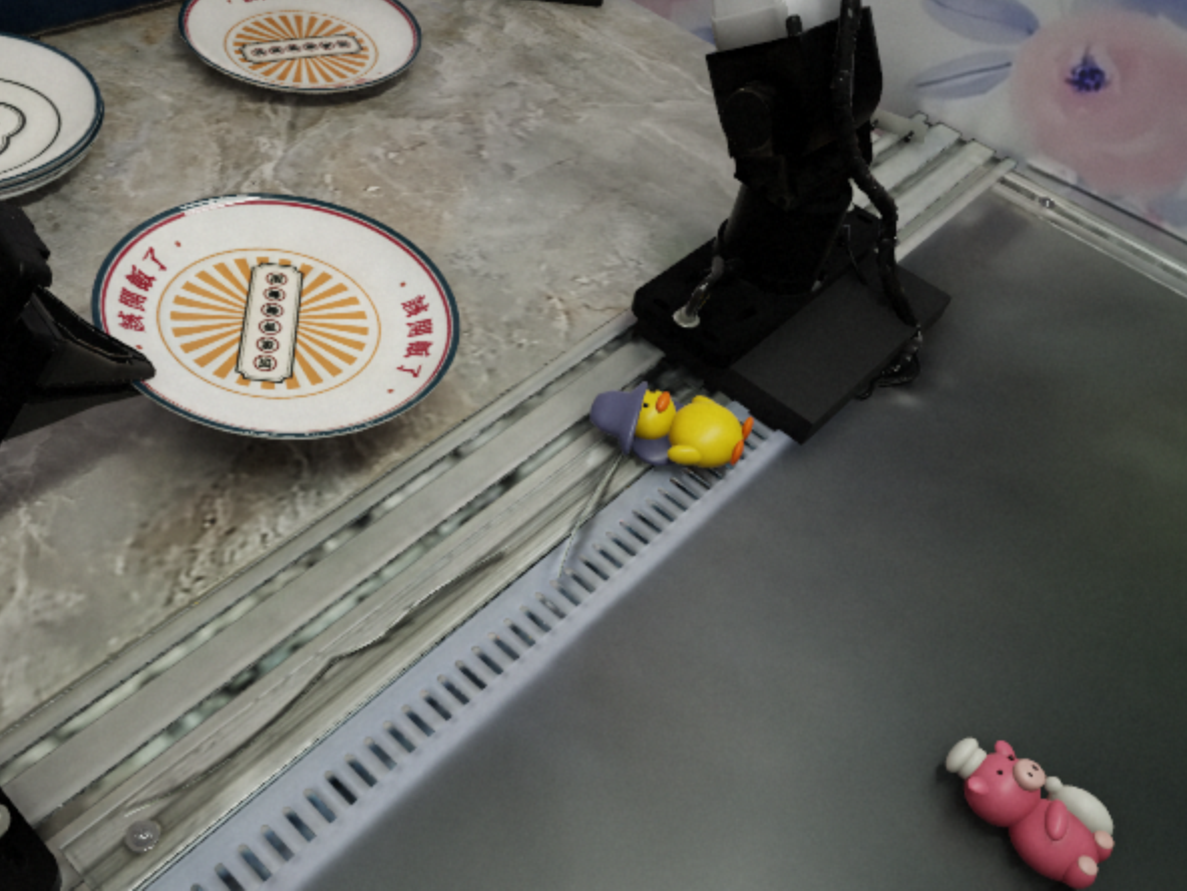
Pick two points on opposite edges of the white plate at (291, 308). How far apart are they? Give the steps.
Actual size ≈ 17.8 cm
Opposite edges: (92, 316), (459, 316)
Apparent size = 459 - 92 = 367 px
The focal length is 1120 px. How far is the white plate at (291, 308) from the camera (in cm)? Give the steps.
Depth = focal length × actual size / apparent size = 1120 × 17.8 / 367 = 54.3 cm
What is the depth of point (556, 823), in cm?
45.8
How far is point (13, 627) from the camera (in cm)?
48.7
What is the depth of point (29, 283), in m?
0.41
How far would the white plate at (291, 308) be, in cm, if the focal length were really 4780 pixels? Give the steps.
Depth = focal length × actual size / apparent size = 4780 × 17.8 / 367 = 231.8 cm
